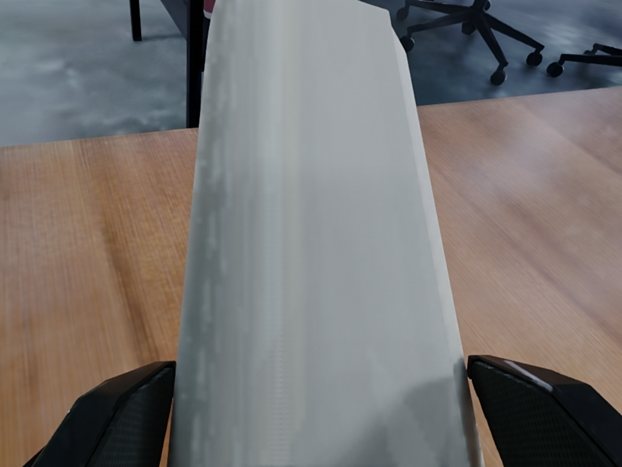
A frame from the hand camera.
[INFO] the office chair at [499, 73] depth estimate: 178.9 cm.
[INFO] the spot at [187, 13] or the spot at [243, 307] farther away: The spot at [187, 13].
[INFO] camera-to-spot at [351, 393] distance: 7.8 cm.
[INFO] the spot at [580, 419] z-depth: 6.6 cm.
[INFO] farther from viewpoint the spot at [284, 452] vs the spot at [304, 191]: The spot at [304, 191].
